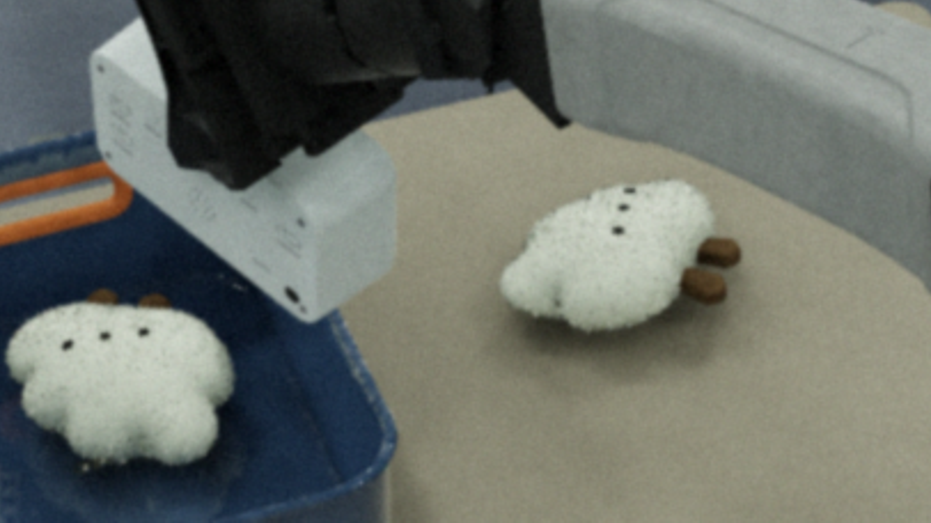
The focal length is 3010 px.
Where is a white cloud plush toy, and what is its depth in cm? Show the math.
Location: (613, 228)
Endpoints: (500, 288), (712, 232)
Size in pixels = √((712 − 500)² + (288 − 232)²) = 219 px
True size ≈ 10.5 cm
Distance = focal length × true size ÷ size in pixels = 3010 × 10.5 ÷ 219 = 144.3 cm
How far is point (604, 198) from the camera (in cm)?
142.0
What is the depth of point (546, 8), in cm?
93.8
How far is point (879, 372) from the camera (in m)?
1.37
